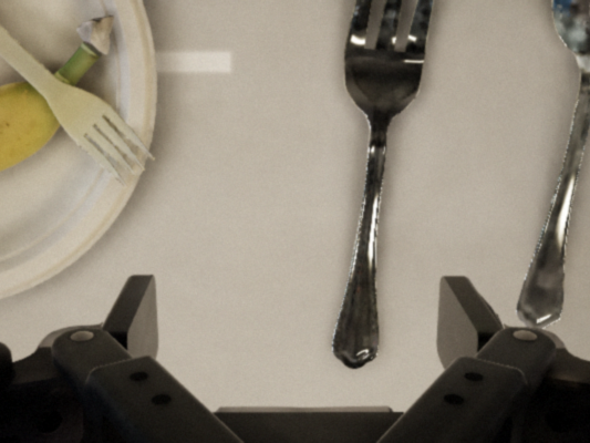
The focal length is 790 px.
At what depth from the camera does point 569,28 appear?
398mm

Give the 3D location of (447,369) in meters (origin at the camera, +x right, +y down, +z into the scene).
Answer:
(0.026, 0.025, 0.132)

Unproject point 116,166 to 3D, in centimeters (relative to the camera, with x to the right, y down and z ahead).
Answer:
(-8.8, -2.7, 38.8)

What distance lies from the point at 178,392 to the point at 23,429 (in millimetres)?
42

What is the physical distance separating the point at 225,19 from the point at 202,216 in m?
0.10

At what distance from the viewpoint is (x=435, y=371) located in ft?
1.41

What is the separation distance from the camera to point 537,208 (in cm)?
41.5

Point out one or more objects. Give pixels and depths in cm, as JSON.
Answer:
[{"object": "silver fork", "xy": [396, 82], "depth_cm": 40.0}, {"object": "silver spoon", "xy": [538, 311], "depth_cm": 42.3}, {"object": "beige plastic fork", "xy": [81, 115], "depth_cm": 38.8}]

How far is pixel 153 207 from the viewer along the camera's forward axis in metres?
0.42

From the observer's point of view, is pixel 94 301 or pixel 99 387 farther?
pixel 94 301

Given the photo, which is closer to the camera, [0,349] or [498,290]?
[0,349]

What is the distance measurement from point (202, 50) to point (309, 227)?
0.351ft

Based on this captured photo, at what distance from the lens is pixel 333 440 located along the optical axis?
0.12m

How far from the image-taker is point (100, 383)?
0.13 metres

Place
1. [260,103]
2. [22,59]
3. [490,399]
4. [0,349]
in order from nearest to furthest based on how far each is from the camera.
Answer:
[490,399]
[0,349]
[22,59]
[260,103]

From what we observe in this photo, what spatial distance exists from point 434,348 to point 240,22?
0.20m

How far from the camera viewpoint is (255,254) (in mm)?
419

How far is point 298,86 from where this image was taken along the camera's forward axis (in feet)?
1.33
